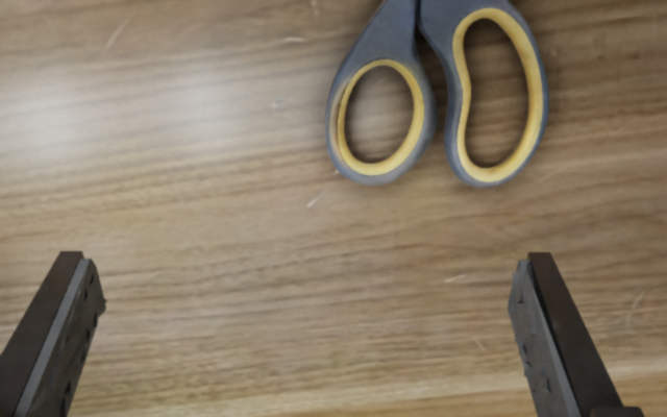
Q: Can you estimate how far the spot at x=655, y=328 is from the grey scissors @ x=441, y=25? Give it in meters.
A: 0.174
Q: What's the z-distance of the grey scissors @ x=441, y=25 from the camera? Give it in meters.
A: 0.240
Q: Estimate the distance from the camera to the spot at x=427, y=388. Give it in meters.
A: 0.312
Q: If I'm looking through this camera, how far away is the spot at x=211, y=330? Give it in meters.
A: 0.295
